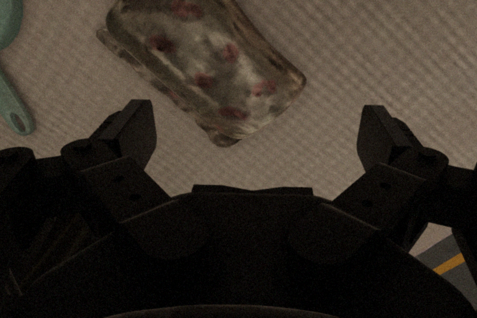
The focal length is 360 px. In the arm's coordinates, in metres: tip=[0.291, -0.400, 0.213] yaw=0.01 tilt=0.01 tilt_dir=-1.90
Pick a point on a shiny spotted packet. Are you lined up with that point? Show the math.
Shiny spotted packet: pixel (222, 83)
Where the gripper would land: (261, 37)
Error right in the image ≈ -0.028 m
Error up in the image ≈ -0.027 m
Image right, in the arm's axes = (cos(yaw), sin(yaw)) = (cos(0.01), sin(0.01)) = (1.000, 0.010)
Image up, in the arm's axes = (-sin(yaw), cos(yaw)) = (-0.010, 1.000)
Move = error right × image right + error up × image up = -0.028 × (1.000, 0.010) + (-0.027) × (-0.010, 1.000) = (-0.028, -0.027) m
Target = tip + move = (0.291, -0.400) + (-0.028, -0.027) = (0.263, -0.427) m
Length of the move = √((-0.028)² + (-0.027)²) = 0.039 m
Lined up (within 0.02 m)? 0.039 ≥ 0.02, so no
